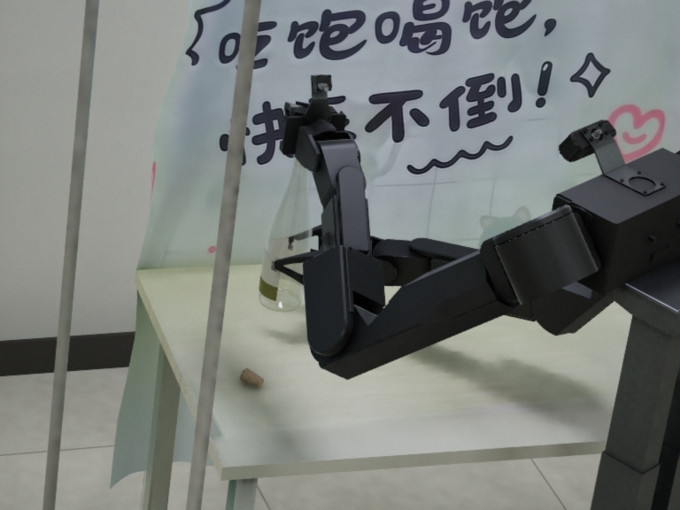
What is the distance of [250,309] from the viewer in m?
4.604

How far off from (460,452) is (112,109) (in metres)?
1.473

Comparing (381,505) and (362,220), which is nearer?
(362,220)

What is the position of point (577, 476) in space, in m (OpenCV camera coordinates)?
(0.489, 0.456, 5.643)

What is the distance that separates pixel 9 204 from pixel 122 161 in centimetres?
24.4

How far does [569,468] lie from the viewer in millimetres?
5665

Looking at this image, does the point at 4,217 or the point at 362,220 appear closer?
the point at 362,220

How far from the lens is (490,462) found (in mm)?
5648

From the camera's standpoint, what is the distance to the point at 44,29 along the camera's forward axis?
534.7cm

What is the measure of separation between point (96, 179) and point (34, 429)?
52.1 centimetres

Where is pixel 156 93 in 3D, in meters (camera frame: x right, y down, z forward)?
(-0.368, -0.324, 5.501)

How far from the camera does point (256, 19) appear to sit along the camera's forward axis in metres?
3.632

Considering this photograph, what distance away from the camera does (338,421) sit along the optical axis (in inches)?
170.60

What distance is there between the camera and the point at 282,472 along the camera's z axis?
422.0cm

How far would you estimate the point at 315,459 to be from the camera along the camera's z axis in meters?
4.232

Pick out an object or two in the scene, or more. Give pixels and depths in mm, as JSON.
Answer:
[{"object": "clear glass wine bottle", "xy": [285, 218], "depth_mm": 4481}]

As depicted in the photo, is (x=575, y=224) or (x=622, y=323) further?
(x=622, y=323)

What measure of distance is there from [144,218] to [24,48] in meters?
0.485
